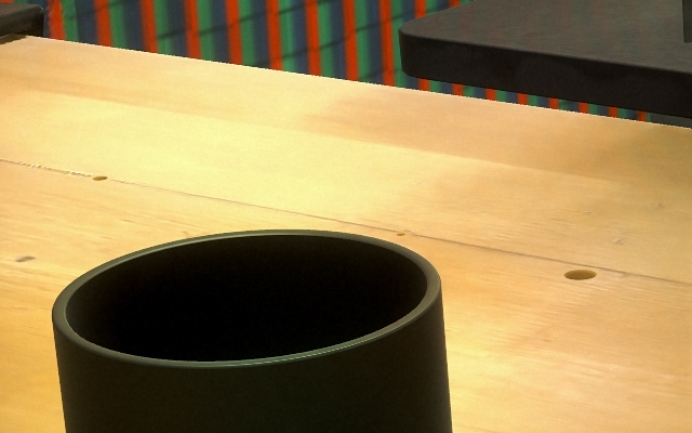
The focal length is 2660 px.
Next, the distance between point (598,192) and point (284,359). Give it in millimetres. Return JSON.

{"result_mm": 342}

Of the two, point (128,43) and point (529,369), which is closest to the camera? Return JSON.

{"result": "point (529,369)"}

Quick one: depth of point (493,29), in millimetres? Return JSON.

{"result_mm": 1124}

Work out how far point (343,113) is from the camera's viewpoint. Give it in millimetres. Return JSON.

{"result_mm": 943}

How much more remote from the camera is point (598,192) than point (284,359), in millimetres? Return JSON.

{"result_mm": 328}

What distance separates point (90,247) from the camera, in millimetres? Return JSON.

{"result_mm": 805}

